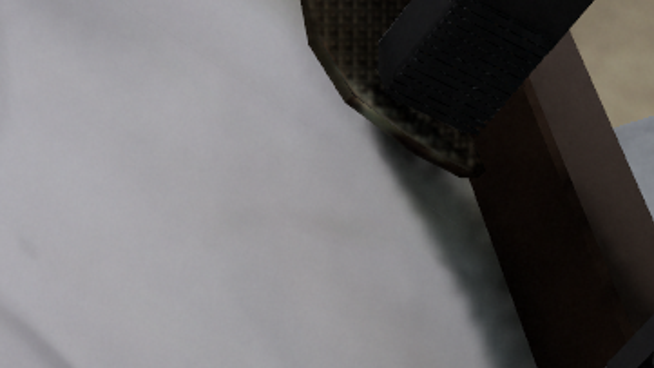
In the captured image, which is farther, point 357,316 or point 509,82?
point 509,82

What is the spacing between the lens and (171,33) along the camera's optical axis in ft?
0.981

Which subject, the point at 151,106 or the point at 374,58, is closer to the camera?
the point at 151,106

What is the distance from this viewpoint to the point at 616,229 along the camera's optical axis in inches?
13.05

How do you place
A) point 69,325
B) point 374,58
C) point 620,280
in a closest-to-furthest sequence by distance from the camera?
point 69,325 < point 620,280 < point 374,58

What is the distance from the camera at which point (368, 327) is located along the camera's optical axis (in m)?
0.284

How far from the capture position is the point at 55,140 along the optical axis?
256 millimetres

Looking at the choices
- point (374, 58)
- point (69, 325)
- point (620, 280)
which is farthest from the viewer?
point (374, 58)

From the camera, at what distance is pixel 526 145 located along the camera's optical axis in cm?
34.0

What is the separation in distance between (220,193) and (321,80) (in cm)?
5.2

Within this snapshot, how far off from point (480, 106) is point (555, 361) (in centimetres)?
3.9

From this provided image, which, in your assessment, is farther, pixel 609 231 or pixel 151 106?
pixel 609 231

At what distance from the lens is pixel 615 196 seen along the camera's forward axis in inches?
13.42

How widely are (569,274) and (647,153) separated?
357mm

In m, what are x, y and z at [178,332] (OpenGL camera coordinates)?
(-0.015, -0.015, -0.248)

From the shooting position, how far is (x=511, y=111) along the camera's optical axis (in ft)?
1.135

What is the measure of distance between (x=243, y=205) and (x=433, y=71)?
0.054 metres

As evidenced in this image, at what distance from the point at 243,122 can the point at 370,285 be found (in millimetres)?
26

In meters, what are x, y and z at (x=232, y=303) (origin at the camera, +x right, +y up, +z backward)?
(-0.010, -0.013, -0.262)

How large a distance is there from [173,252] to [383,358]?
35 millimetres

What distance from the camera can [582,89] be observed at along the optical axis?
1.196 ft

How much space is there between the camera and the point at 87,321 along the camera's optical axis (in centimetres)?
23.5

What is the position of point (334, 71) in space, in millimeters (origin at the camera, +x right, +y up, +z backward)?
(1, 15, -326)
